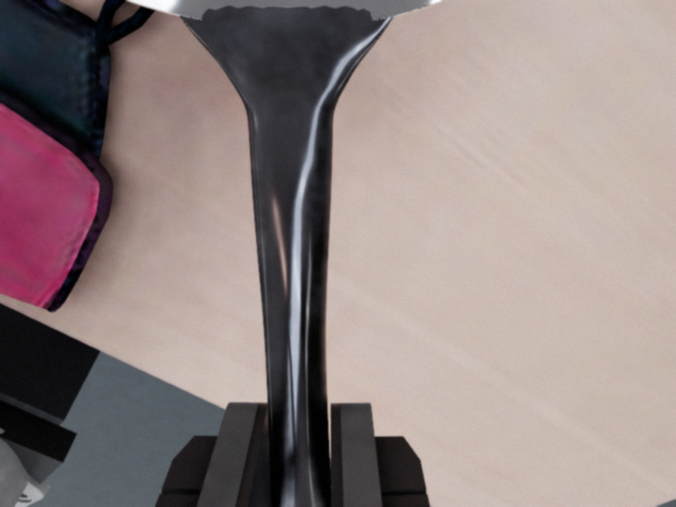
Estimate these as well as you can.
Operator: Taking 40cm as the threshold, is point (369,145) beyond it from the camera?
[A] No
[B] Yes
Robot: [A]
Operator: Taking 50cm as the threshold, is point (92,51) beyond it from the camera?
[A] Yes
[B] No
Robot: [B]
Operator: Taking 20cm as the threshold, is point (531,459) beyond it from the camera?
[A] Yes
[B] No
Robot: [A]
Operator: Taking 50cm as the threshold, is point (55,31) beyond it from the camera?
[A] Yes
[B] No
Robot: [B]
Operator: Taking 20cm as the threshold, is point (45,418) beyond it from the camera?
[A] No
[B] Yes
Robot: [B]
Operator: Taking 10cm as the threshold, is point (55,25) beyond it from the camera?
[A] Yes
[B] No
Robot: [A]
Operator: Check whether the distance from the camera to point (632,93) is below 10cm.
[A] No
[B] Yes
Robot: [A]
